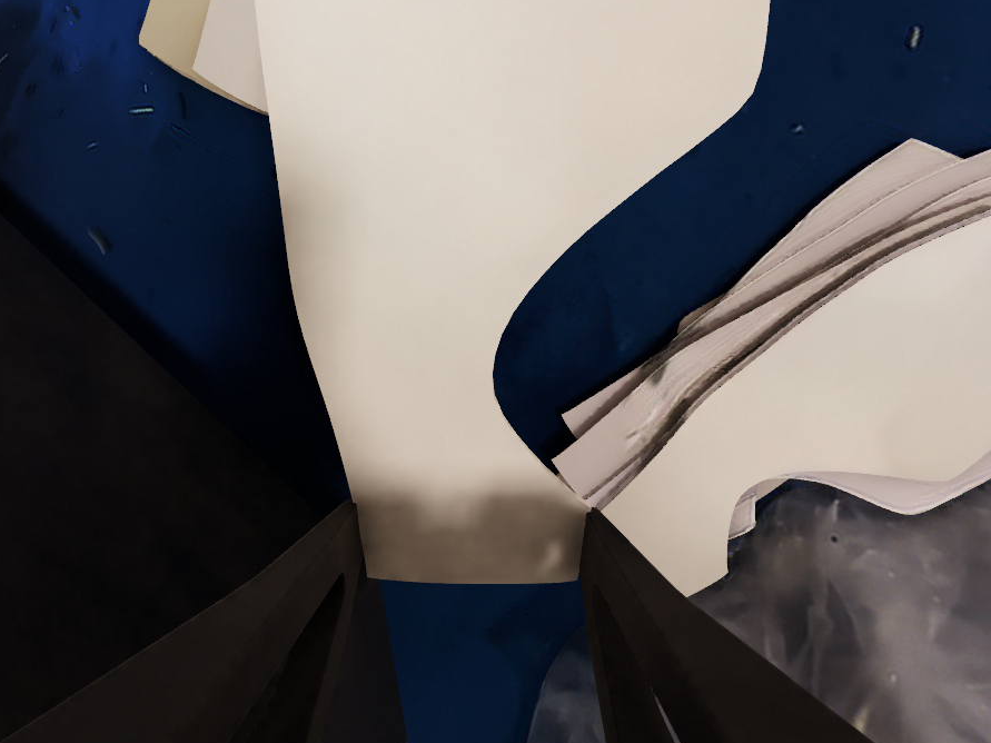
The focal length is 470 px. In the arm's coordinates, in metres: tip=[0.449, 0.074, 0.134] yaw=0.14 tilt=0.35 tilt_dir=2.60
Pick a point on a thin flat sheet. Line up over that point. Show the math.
Thin flat sheet: at (912, 155)
Spot straight below the gripper: (546, 382)
Offset right in the image ≈ 0.123 m
Offset up in the image ≈ 0.096 m
Image right, in the arm's axes = (cos(yaw), sin(yaw)) = (cos(0.14), sin(0.14)) = (0.990, 0.140)
Image up, in the arm's axes = (-sin(yaw), cos(yaw)) = (-0.140, 0.990)
Move = offset right * image right + offset up * image up = 0.123 * (0.990, 0.140) + 0.096 * (-0.140, 0.990) = (0.108, 0.112) m
Goal = tip + move = (0.449, 0.074) + (0.108, 0.112) = (0.557, 0.186) m
Length of the move = sqrt(0.108^2 + 0.112^2) = 0.156 m
Lined up already (within 0.02 m)? 0.156 >= 0.02, so no
